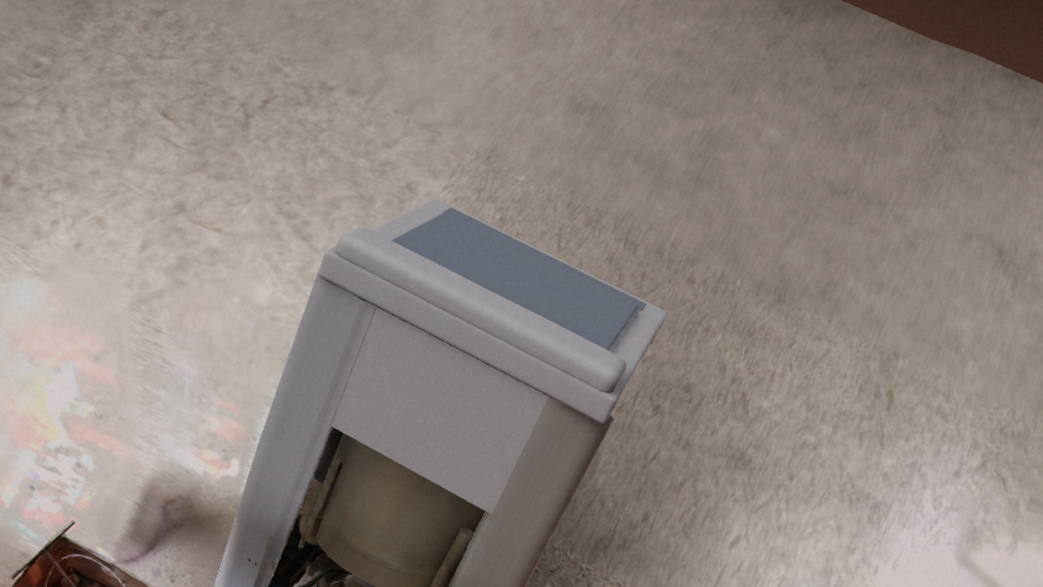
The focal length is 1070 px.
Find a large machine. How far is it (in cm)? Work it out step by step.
Location: (419, 439)
Endpoints: (276, 392), (553, 535)
Size in the image = sqrt((553 - 276)^2 + (535 - 392)^2) = 312 px
Real size: about 58.2 cm
Depth = focal length * real size / size in the image = 1070 * 58.2 / 312 = 199.6 cm
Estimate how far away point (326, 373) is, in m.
1.98
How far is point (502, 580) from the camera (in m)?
2.00
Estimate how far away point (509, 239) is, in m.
2.31
